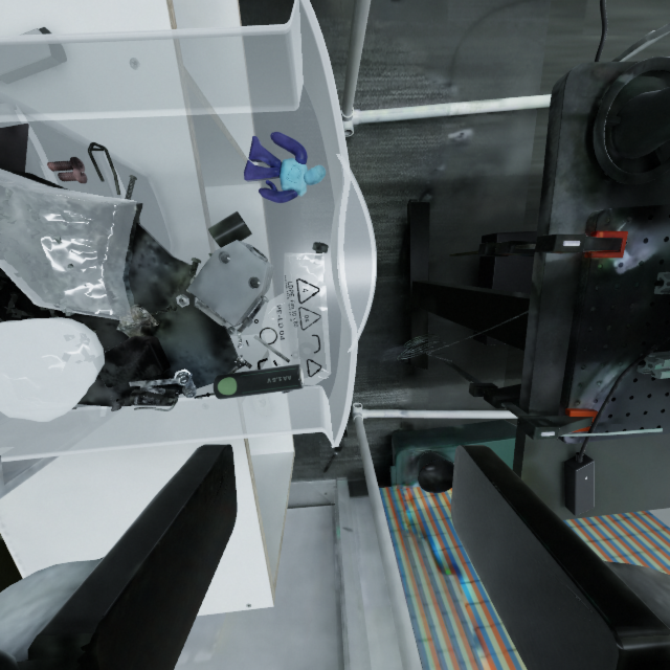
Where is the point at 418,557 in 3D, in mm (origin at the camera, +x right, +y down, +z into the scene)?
(261, 698, 844)

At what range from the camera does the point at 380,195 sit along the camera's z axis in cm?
97.2

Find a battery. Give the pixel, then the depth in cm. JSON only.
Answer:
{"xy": [278, 380], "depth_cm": 14.7}

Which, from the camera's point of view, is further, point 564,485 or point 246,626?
point 246,626

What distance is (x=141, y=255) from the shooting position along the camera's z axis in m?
0.14

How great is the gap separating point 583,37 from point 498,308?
3.678ft

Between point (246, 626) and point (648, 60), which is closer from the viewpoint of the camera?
point (648, 60)

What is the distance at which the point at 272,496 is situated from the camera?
526mm

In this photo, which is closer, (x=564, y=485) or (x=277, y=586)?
(x=564, y=485)

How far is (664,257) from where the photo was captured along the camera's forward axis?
0.32m

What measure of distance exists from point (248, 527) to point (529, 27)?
153.5cm

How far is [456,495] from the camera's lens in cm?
6.4

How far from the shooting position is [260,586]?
1.169 feet

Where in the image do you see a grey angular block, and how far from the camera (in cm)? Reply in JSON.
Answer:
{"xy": [238, 271], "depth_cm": 12.8}

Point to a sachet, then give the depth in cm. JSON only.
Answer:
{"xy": [294, 328], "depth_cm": 15.1}

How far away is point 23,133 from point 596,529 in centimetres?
145.7

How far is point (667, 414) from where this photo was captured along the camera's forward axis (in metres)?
0.37

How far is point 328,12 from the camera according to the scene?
2.744ft

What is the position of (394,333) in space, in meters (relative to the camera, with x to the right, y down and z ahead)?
(0.242, -0.006, 1.103)

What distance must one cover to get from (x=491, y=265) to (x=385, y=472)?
99.8cm
